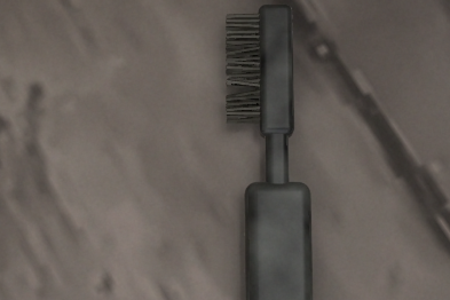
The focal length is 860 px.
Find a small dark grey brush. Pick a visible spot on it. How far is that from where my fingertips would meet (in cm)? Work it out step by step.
Where the fingertips would meet: at (274, 285), depth ≈ 13.2 cm
Small dark grey brush: at (271, 253), depth ≈ 21.6 cm
Ahead = object depth - fingertip depth = 21.6 - 13.2 = 8.4 cm
Right of the fingertips ≈ 1.3 cm
Down from the fingertips ≈ 0.0 cm
Straight-line distance = sqrt(ahead^2 + right^2 + down^2) = sqrt(8.4^2 + 1.3^2 + 0.0^2) = 8.5 cm
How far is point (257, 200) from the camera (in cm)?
21.9
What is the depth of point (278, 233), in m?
0.217
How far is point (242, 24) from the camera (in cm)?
22.8
